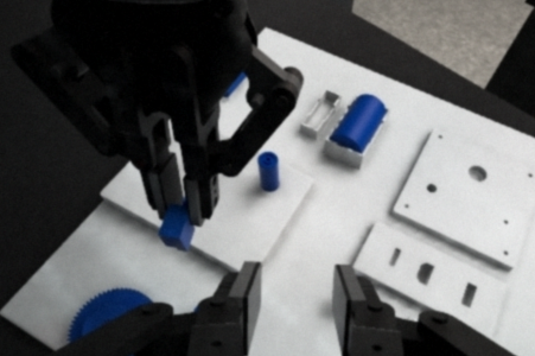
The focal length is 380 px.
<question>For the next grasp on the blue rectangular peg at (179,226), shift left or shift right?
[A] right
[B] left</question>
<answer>[B] left</answer>
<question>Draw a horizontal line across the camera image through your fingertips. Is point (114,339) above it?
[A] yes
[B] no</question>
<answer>[B] no</answer>
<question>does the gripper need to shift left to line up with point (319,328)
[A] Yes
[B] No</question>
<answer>[B] No</answer>
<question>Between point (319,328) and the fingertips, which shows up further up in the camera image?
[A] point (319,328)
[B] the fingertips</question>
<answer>[B] the fingertips</answer>
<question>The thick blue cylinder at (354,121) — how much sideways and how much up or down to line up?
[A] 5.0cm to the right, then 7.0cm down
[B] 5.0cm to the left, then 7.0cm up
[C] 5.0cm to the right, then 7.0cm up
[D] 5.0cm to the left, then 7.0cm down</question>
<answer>[C] 5.0cm to the right, then 7.0cm up</answer>
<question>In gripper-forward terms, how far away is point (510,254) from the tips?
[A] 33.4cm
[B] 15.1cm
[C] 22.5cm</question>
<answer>[B] 15.1cm</answer>
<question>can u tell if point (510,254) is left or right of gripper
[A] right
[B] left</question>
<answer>[A] right</answer>
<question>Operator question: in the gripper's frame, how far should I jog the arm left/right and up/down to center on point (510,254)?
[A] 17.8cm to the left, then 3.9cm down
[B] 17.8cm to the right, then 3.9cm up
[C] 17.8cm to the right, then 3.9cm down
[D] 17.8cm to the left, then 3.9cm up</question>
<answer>[C] 17.8cm to the right, then 3.9cm down</answer>
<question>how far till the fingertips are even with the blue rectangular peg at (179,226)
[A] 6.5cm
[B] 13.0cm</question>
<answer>[A] 6.5cm</answer>
